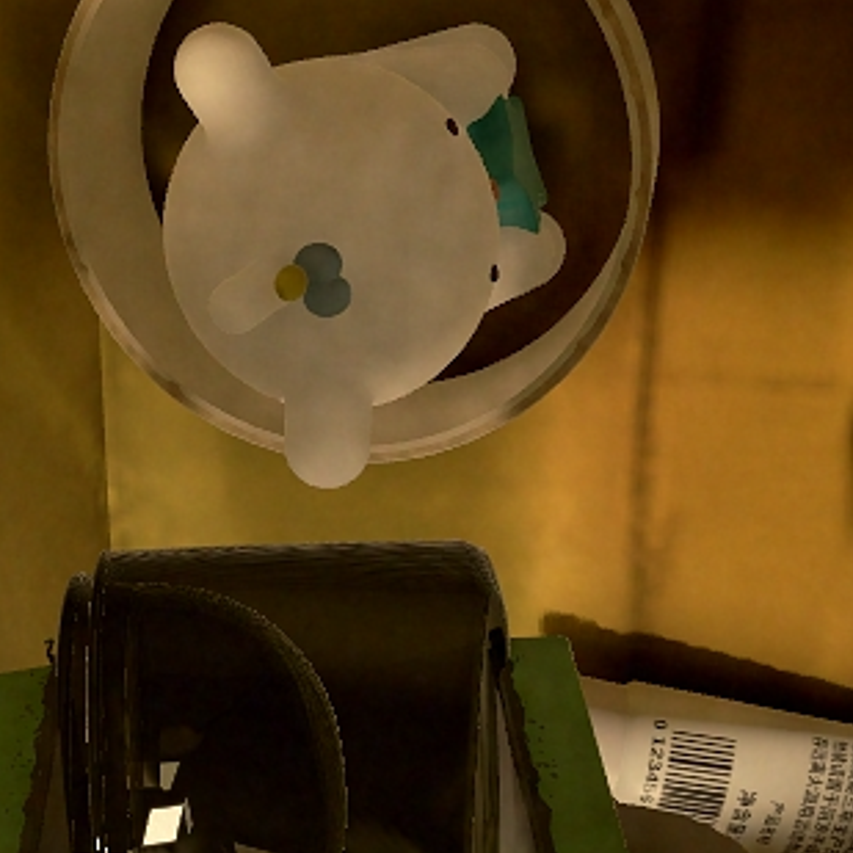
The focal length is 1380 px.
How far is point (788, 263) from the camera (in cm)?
20.2
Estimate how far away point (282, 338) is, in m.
0.163
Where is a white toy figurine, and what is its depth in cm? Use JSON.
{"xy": [327, 180], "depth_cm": 15.7}
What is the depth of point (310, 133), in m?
0.159
